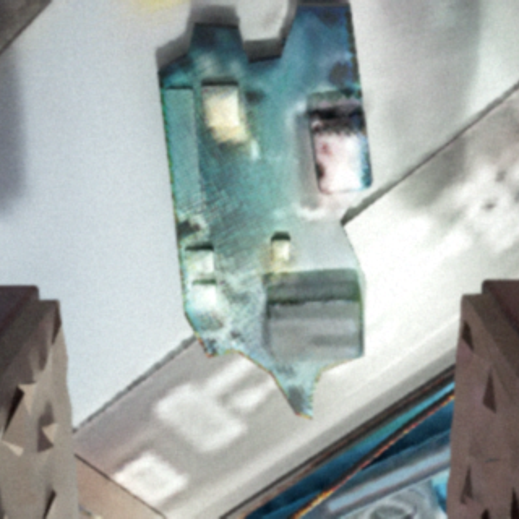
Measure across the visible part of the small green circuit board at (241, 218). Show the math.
Real size ≈ 1.7 cm
Endpoints: (175, 226), (348, 206)
Apparent size = √((348 − 175)² + (226 − 206)²) = 174 px
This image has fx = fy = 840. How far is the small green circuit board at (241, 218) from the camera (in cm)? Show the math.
Depth = focal length × real size / apparent size = 840 × 1.7 / 174 = 8.2 cm
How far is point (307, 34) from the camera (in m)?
0.074
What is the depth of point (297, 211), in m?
0.084
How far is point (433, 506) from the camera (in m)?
0.123
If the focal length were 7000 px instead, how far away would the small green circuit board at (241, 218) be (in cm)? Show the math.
Depth = focal length × real size / apparent size = 7000 × 1.7 / 174 = 68.4 cm
